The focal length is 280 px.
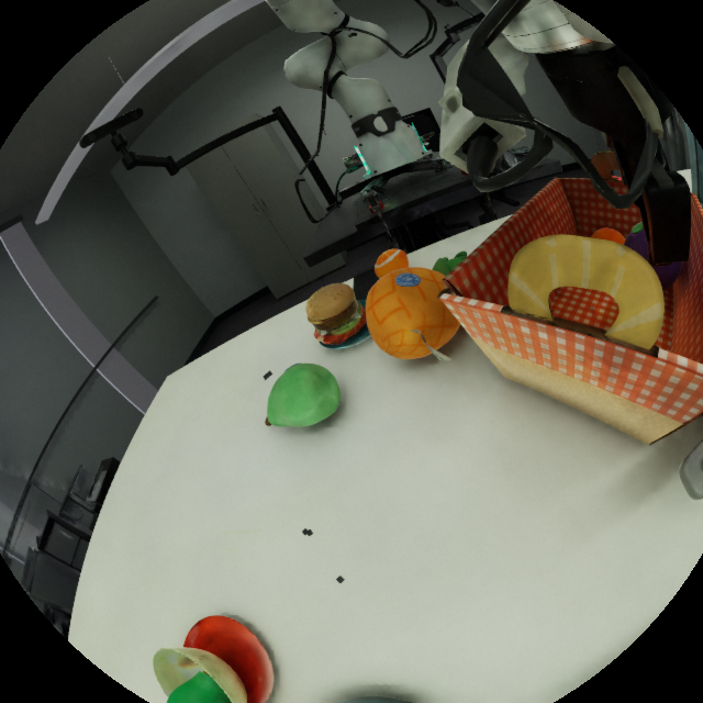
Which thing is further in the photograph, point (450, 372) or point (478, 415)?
point (450, 372)

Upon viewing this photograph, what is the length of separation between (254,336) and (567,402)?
52.5 cm

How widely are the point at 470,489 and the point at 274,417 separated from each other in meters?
0.193

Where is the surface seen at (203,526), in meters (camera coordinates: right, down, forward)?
(-0.162, 0.192, 0.235)

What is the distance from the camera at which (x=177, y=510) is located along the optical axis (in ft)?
0.887

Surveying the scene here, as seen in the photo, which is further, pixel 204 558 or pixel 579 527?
pixel 204 558

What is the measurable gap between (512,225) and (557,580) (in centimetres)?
25.4

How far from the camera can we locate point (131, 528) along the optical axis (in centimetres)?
27.7

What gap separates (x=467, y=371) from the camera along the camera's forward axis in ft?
0.771

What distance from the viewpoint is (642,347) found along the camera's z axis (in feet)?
0.227

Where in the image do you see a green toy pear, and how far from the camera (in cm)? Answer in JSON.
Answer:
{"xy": [304, 404], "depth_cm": 23.4}

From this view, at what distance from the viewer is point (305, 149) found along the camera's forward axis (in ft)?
2.582

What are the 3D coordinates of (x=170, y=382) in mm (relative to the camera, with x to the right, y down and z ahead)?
(-479, 83, 630)

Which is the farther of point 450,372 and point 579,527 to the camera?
point 450,372

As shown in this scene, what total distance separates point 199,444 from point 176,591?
0.218 meters

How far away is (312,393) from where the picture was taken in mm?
239

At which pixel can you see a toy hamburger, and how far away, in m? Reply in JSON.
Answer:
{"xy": [334, 324], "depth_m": 0.337}

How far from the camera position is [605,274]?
0.260ft

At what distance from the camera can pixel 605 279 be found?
80 mm
